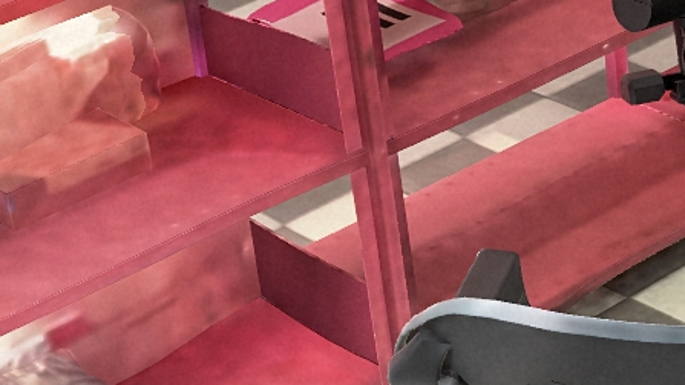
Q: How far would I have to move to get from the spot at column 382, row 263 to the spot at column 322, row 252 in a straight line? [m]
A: Roughly 0.49 m
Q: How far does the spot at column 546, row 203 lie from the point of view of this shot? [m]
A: Roughly 3.71 m
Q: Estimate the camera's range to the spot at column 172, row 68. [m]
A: Roughly 3.36 m
